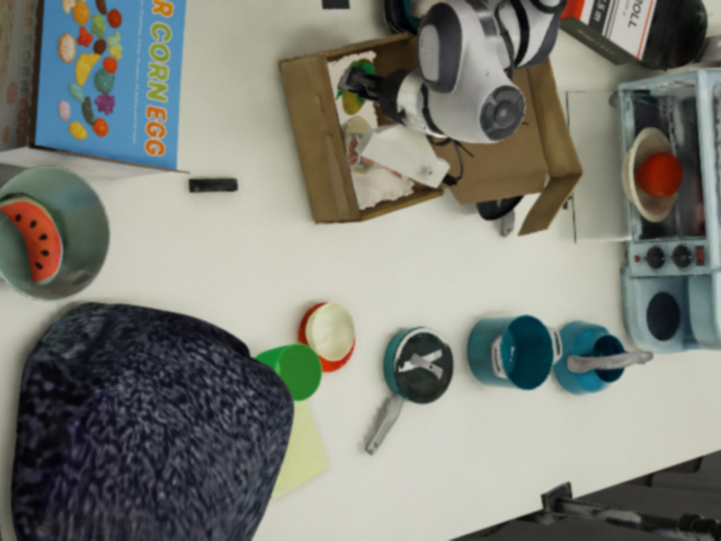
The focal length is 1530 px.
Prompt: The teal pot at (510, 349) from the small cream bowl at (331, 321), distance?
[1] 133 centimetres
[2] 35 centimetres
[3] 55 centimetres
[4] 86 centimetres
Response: [2] 35 centimetres

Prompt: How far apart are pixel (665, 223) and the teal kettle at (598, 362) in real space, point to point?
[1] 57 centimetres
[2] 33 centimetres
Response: [2] 33 centimetres

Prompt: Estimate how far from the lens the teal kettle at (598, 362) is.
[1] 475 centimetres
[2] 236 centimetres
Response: [2] 236 centimetres

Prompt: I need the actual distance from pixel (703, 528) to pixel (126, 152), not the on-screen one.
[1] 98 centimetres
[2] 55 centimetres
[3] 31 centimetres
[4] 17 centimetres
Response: [1] 98 centimetres

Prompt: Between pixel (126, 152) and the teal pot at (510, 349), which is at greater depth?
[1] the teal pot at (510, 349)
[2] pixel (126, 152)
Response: [1] the teal pot at (510, 349)

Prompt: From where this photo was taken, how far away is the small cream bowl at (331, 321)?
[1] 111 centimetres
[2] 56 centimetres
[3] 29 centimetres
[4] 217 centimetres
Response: [4] 217 centimetres

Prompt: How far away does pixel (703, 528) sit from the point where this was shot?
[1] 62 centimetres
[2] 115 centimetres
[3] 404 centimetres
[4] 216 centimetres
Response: [4] 216 centimetres

